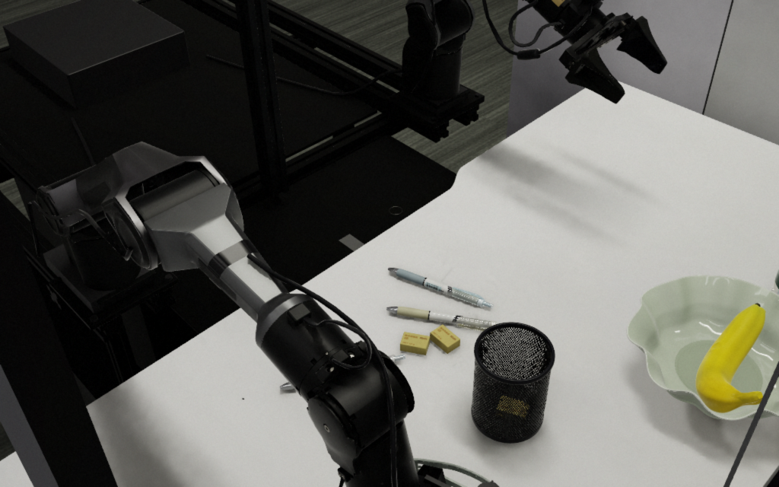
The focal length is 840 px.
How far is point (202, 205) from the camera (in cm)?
71.1
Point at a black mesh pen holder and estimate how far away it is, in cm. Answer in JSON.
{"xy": [512, 389], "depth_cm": 84.5}
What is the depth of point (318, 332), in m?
0.626
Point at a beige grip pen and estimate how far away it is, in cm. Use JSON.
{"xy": [471, 324], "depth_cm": 102.9}
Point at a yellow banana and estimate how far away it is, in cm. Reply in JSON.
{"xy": [737, 345], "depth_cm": 95.1}
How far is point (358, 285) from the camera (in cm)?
109.5
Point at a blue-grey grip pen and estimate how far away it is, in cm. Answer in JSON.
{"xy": [434, 284], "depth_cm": 107.9}
